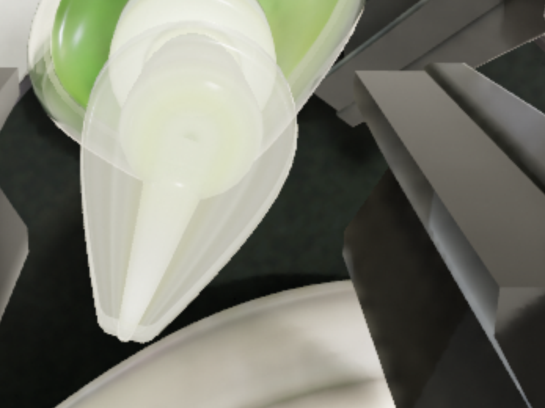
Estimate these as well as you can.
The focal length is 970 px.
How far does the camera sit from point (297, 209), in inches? 11.3
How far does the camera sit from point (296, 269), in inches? 11.5
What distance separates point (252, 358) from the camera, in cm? 18.4
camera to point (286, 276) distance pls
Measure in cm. 29.4
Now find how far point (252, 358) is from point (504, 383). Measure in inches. 4.7
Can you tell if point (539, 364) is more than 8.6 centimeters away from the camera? No
